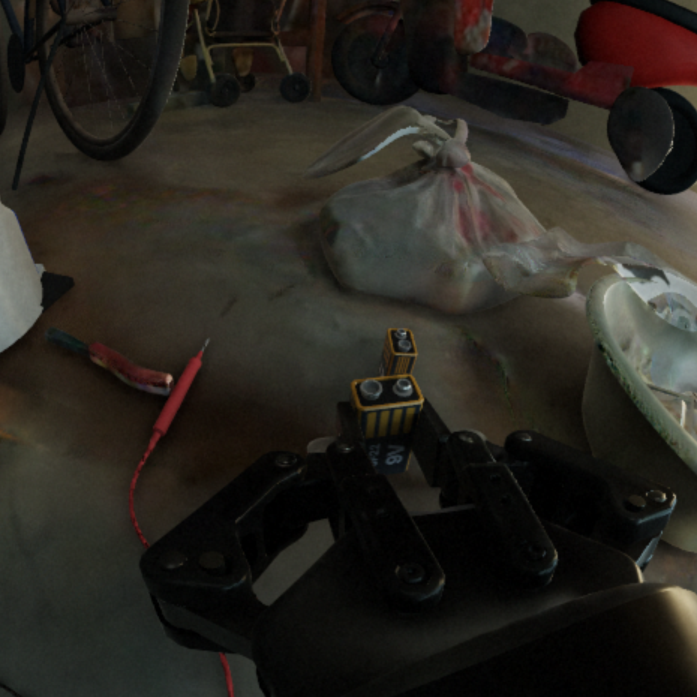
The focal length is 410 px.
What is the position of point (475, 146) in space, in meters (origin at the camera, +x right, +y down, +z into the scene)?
(0.385, -0.583, 1.061)

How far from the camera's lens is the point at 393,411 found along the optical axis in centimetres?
14.9

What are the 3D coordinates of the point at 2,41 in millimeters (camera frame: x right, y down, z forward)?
(-1077, -988, 690)

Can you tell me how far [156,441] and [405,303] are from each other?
0.805ft

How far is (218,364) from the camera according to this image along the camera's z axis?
285mm

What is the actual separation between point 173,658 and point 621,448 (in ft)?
0.885

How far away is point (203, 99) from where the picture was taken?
1.245 m

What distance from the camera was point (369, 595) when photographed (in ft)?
0.222

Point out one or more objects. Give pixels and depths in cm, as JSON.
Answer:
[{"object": "tied white plastic bag", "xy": [391, 216], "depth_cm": 32.7}, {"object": "clear plastic bag", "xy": [528, 272], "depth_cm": 29.2}]

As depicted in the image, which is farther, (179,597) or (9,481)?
(9,481)

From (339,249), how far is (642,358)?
0.309m

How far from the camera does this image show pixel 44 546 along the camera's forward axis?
0.523 feet

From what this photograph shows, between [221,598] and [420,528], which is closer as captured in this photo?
[221,598]

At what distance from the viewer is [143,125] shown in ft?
1.741

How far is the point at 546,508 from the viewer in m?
0.118

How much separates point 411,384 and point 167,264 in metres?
0.320

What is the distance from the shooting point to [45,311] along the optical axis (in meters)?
0.302

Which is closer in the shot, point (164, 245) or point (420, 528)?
point (420, 528)
